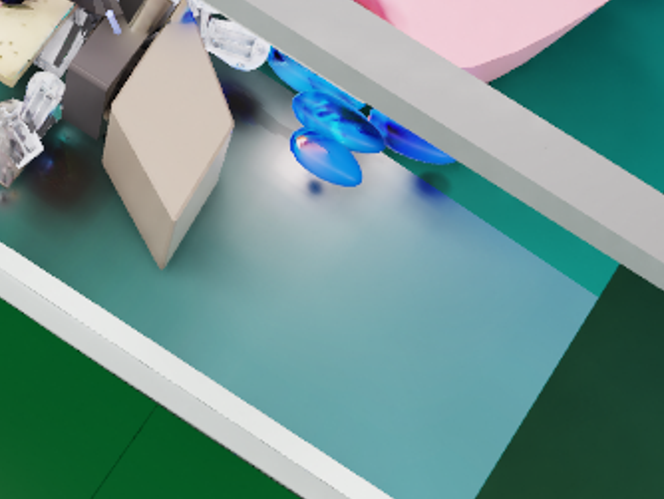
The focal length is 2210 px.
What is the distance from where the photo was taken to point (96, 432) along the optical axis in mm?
2351

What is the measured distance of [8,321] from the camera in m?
2.381

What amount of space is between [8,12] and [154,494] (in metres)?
0.570

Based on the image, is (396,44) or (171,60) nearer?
(396,44)

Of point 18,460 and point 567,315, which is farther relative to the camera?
point 567,315

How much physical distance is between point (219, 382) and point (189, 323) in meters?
0.075

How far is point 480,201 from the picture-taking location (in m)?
2.531

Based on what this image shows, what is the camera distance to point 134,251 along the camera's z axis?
2436mm

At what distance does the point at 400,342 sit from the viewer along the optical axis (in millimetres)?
2449

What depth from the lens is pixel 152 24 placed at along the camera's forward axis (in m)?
2.393

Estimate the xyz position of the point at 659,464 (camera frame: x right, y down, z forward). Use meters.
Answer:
(0.475, 0.312, 3.248)

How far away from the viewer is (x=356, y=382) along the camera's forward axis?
7.946ft

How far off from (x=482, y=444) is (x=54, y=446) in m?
0.465

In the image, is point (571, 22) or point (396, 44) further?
point (571, 22)

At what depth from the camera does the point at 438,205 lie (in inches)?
99.21

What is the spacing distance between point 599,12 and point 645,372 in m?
0.809

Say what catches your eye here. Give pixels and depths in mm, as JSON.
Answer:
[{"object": "beige angular block", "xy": [183, 104], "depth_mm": 2356}]

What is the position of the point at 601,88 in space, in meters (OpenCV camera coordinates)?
(0.316, -0.189, 2.614)
